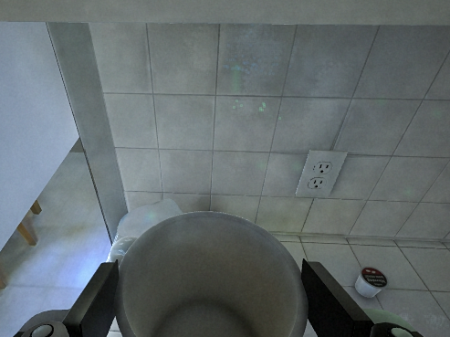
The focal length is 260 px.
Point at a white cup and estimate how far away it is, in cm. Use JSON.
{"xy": [227, 293], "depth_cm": 18.9}
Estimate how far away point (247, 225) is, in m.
0.141
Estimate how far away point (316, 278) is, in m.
0.100
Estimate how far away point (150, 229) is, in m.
0.138
